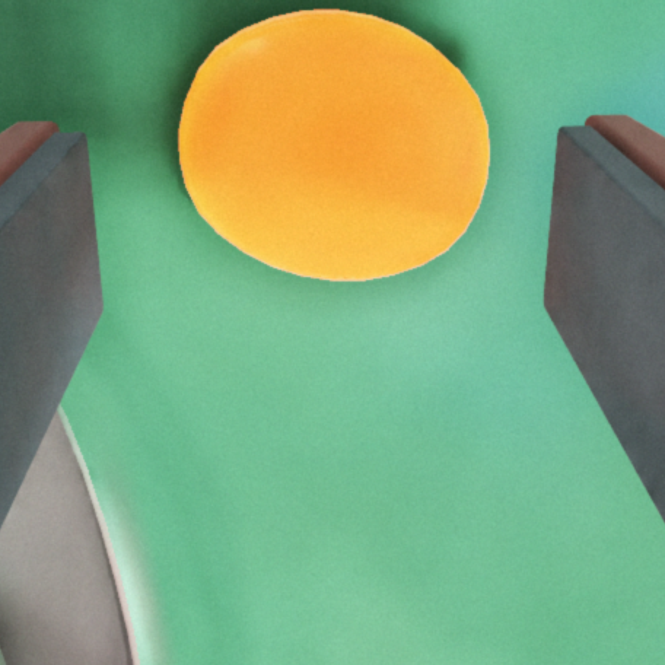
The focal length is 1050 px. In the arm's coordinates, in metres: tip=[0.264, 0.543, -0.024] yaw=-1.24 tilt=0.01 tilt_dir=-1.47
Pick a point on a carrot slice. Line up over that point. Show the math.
Carrot slice: pixel (282, 133)
Spot straight below the gripper: (317, 163)
Offset right in the image ≈ -0.004 m
Offset up in the image ≈ 0.004 m
Image right, in the arm's axes = (cos(yaw), sin(yaw)) = (cos(-1.24), sin(-1.24)) = (0.325, -0.946)
Image up, in the arm's axes = (-sin(yaw), cos(yaw)) = (0.946, 0.325)
Move = offset right × image right + offset up × image up = -0.004 × (0.325, -0.946) + 0.004 × (0.946, 0.325) = (0.002, 0.005) m
Target = tip + move = (0.264, 0.543) + (0.002, 0.005) = (0.266, 0.548) m
Distance to move = √(0.002² + 0.005²) = 0.005 m
Lined up before moving (within 0.02 m)? 0.005 < 0.02, so yes
